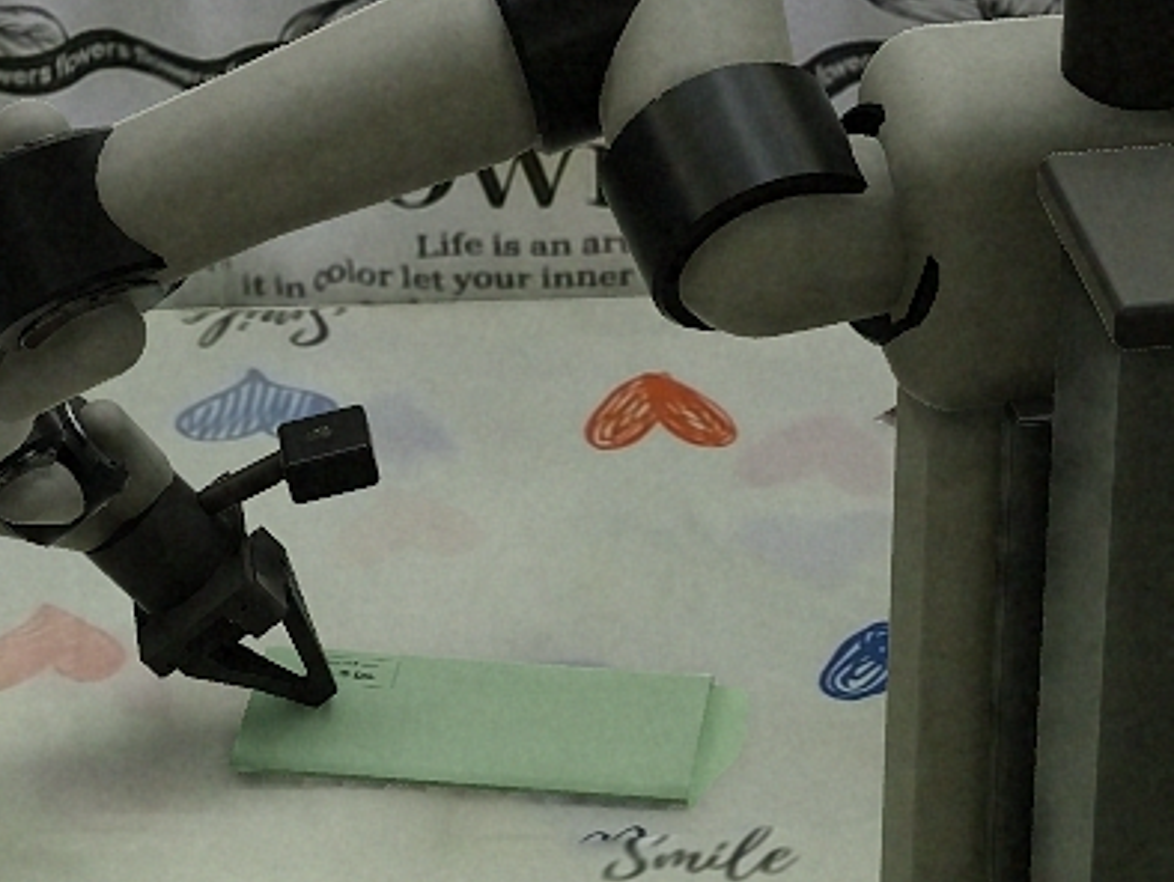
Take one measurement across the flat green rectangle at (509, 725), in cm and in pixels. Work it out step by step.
Real size ≈ 23.3 cm
Opposite edges: (247, 705), (741, 743)
Apparent size = √((741 − 247)² + (743 − 705)²) = 495 px
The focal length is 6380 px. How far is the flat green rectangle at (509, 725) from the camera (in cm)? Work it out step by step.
Distance = focal length × real size / apparent size = 6380 × 23.3 / 495 = 300.3 cm
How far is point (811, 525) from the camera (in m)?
3.154
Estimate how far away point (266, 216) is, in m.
2.528
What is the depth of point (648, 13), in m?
2.498
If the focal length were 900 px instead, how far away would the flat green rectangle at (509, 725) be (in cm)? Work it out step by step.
Distance = focal length × real size / apparent size = 900 × 23.3 / 495 = 42.4 cm
